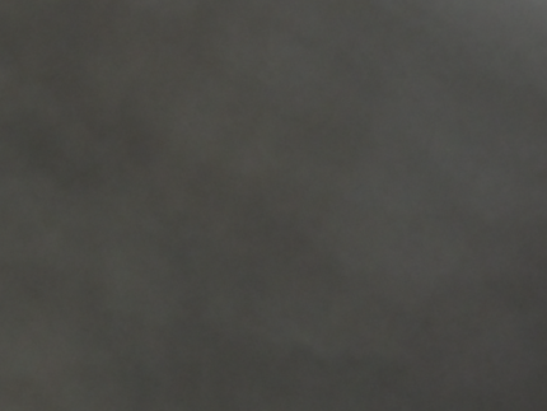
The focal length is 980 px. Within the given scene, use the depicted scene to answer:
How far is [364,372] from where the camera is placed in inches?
5.83

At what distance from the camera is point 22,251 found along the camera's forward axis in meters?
0.160

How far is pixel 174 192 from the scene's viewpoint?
6.49 inches

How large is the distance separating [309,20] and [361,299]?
0.190 feet

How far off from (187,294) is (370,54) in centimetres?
5.7

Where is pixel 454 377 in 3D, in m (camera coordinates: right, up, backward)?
(0.027, -0.026, -0.147)

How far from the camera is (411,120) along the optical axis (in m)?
0.171

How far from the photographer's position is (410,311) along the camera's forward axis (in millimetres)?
153

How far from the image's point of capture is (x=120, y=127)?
17.2cm

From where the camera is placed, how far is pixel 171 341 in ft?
0.497

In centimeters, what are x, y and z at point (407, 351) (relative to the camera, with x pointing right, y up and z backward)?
(2.1, -2.2, -14.9)

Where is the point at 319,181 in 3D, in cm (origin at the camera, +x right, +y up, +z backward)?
(0.8, 0.4, -16.5)

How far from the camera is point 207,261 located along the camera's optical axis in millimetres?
158

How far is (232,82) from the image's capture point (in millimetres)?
176
